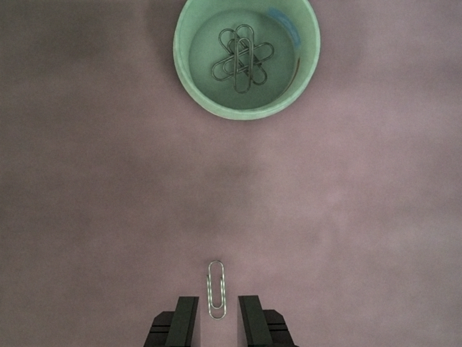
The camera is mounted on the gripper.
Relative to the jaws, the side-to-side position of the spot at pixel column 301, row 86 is three centimetres to the right.
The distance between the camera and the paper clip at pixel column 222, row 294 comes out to twenty centimetres.
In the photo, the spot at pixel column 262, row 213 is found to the right of the gripper.
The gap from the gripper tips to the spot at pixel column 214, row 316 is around six centimetres.
